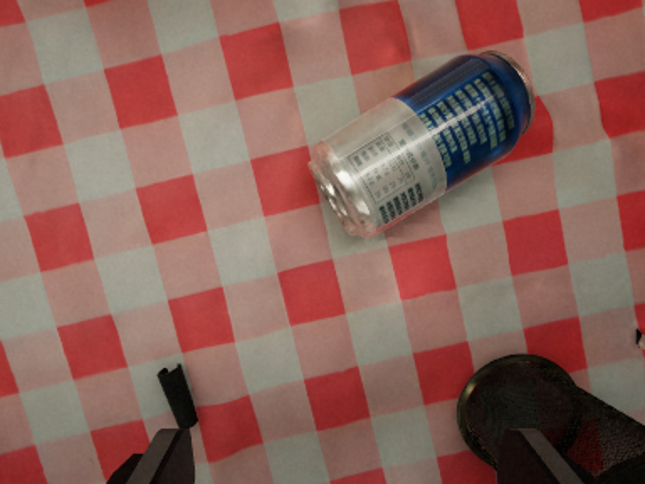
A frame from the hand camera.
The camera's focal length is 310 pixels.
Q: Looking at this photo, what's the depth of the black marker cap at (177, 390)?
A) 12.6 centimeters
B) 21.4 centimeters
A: B) 21.4 centimeters
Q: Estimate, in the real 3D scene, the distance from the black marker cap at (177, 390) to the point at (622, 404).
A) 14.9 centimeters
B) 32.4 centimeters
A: B) 32.4 centimeters
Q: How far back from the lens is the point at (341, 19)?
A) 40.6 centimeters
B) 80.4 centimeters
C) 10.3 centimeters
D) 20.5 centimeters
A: D) 20.5 centimeters
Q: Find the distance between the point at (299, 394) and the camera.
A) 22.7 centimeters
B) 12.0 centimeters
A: A) 22.7 centimeters
